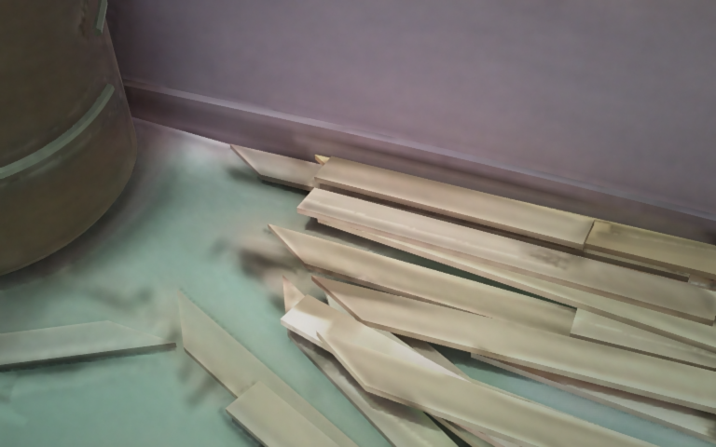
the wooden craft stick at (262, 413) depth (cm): 19.4
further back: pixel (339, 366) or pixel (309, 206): pixel (309, 206)
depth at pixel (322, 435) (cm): 18.9
